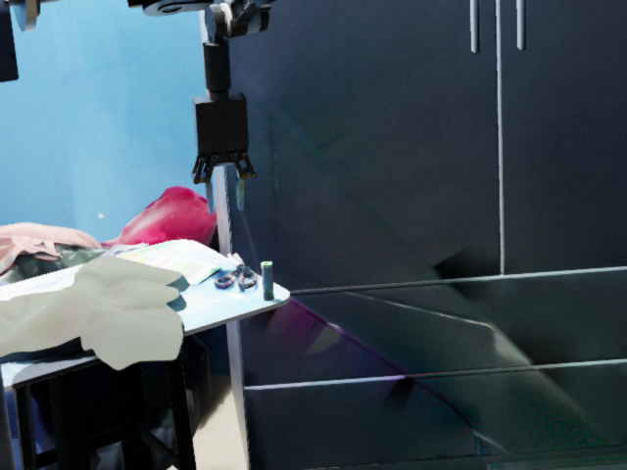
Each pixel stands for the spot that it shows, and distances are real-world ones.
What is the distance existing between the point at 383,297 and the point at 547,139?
1.458 feet

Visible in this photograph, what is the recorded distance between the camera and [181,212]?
3.60 m

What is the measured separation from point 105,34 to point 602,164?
3.974ft

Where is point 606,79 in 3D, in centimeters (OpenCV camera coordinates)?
(55.2, -29.2, 298.2)

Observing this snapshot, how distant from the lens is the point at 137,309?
2733mm

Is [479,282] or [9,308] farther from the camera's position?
[479,282]

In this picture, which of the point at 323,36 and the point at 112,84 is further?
the point at 112,84

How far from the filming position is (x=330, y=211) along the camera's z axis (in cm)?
305.3

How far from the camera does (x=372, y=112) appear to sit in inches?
117.48

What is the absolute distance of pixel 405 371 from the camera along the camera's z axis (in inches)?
125.33

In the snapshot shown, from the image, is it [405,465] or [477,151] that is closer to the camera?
[477,151]

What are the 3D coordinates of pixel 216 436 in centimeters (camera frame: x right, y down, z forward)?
(-21.7, 44.7, 352.3)

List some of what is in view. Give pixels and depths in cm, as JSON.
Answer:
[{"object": "grey garment", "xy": [102, 314], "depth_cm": 266.9}, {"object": "scissors", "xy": [242, 268], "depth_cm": 295.9}, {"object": "green ended thread spool", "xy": [265, 283], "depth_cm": 281.7}]

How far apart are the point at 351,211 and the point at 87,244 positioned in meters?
0.79

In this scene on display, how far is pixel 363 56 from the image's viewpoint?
9.659 ft

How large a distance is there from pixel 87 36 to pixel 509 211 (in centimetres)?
112.8

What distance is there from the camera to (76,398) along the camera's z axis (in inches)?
109.31

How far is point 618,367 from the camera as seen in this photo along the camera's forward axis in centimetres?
320.2
